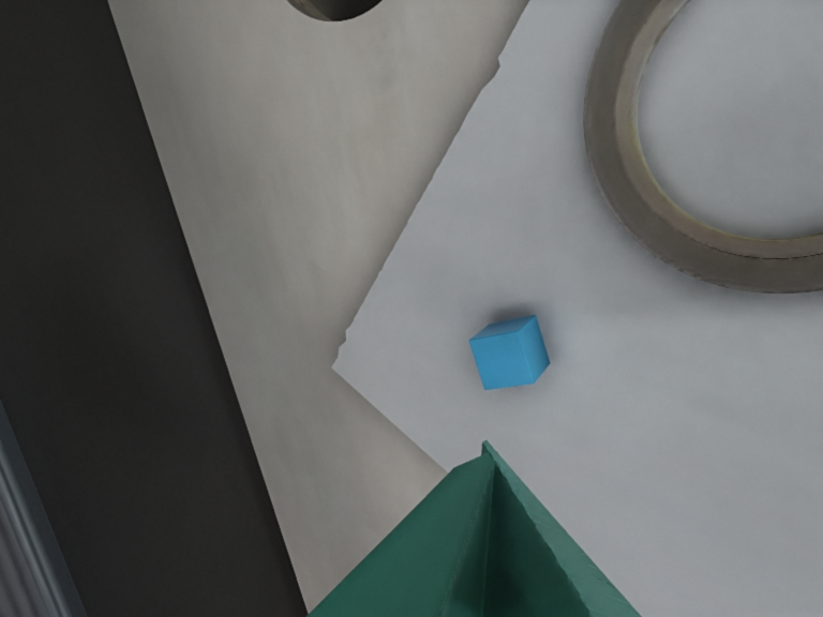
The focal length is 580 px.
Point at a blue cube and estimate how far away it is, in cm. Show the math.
Location: (500, 356)
Opposite edges: (475, 364), (544, 343)
Span in pixels = sqrt((544 - 475)^2 + (364 - 343)^2) = 72 px
True span: about 2.7 cm
Distance from the camera = focal length * true span / span in pixels = 580 * 2.7 / 72 = 21.8 cm
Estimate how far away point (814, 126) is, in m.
0.161
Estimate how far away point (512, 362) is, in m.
0.205
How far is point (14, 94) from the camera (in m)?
0.251
